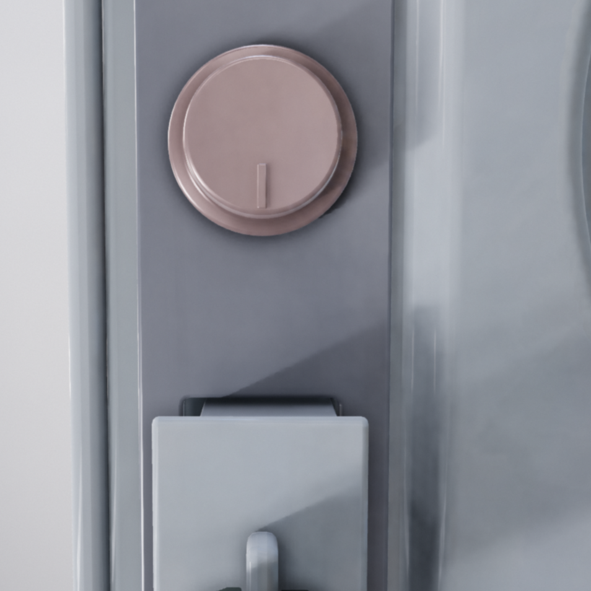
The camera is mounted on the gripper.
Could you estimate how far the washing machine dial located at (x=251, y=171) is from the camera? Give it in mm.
Roughly 187 mm.
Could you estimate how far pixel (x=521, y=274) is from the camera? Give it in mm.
Roughly 196 mm.
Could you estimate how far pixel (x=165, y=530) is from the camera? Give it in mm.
Roughly 176 mm.
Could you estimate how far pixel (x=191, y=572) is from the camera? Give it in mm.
Roughly 177 mm.
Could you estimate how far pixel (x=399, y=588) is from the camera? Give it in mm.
Roughly 221 mm.
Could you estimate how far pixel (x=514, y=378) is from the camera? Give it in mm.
Roughly 198 mm.
